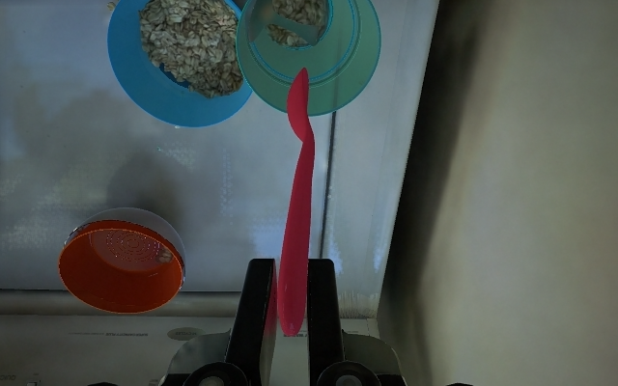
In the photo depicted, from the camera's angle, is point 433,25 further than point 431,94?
No

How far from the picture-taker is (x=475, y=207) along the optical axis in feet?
1.36

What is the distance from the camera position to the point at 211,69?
1.224 feet

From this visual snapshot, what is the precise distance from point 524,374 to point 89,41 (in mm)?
461

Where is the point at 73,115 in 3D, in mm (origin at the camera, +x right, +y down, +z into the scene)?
(-229, -76, 401)

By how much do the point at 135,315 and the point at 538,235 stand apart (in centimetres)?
49.3

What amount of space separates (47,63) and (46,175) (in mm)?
123

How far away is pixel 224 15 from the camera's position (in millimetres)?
340

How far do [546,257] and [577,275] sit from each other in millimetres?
34

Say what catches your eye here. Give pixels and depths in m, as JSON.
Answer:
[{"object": "orange bowl", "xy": [86, 272], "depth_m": 0.445}]

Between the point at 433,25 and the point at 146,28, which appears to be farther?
the point at 433,25

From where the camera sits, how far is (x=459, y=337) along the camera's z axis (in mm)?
444

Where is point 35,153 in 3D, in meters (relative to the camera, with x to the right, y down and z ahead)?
(-0.281, -0.040, 0.422)

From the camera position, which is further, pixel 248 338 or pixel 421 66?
pixel 421 66

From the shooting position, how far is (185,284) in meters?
0.54

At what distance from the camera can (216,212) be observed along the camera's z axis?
1.542ft

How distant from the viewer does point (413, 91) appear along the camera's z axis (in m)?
0.40

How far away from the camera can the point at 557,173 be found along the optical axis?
291 millimetres
